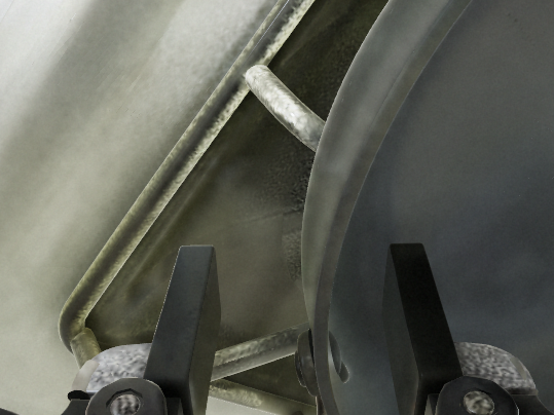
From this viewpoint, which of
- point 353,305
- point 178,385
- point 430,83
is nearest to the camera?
point 178,385

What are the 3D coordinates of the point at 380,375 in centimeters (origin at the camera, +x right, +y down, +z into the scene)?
(3.1, 5.1, 19.0)

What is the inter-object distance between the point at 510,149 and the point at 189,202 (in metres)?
0.100

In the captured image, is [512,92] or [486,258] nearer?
[512,92]

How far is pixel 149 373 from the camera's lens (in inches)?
4.09

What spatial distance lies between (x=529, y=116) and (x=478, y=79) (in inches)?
0.94

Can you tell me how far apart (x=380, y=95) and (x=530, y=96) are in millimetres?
83

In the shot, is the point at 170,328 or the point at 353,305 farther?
the point at 353,305

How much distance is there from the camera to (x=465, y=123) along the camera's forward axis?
0.548ft

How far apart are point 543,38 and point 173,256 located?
13.6cm

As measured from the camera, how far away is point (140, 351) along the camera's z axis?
11.1cm

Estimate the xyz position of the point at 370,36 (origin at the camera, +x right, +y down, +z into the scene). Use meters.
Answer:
(0.018, -0.034, 0.123)

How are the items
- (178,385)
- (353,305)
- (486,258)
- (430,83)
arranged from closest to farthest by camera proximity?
(178,385) → (430,83) → (353,305) → (486,258)

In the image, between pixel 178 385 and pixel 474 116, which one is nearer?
pixel 178 385

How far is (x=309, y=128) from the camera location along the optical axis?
0.519ft

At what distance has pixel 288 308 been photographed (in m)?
0.255

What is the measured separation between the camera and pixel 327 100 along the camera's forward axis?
0.210 meters

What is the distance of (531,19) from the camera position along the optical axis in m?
0.156

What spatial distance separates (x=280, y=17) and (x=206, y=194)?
0.067m

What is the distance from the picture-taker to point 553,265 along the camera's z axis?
213mm

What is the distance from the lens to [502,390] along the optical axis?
0.094 m

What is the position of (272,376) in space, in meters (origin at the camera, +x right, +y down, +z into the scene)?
(-0.002, 0.069, 0.259)

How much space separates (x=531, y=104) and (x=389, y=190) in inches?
1.83
